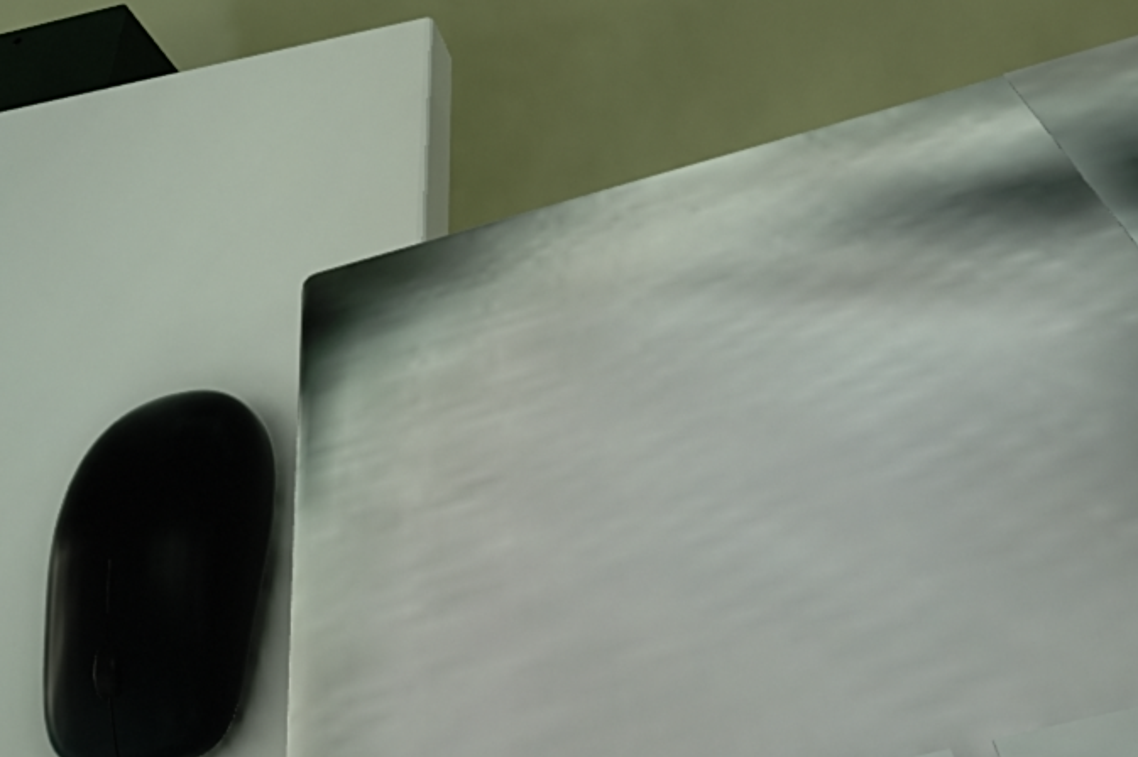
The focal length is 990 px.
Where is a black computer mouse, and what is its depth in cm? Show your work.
Location: (136, 551)
Edges: (49, 561), (258, 601)
Span in pixels = √((258 - 49)² + (601 - 561)²) = 213 px
True span ≈ 5.9 cm
Depth = focal length · true span / span in pixels = 990 · 5.9 / 213 = 27.4 cm
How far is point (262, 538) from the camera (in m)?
0.294
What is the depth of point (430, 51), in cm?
40.1
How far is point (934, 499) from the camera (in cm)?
9.7
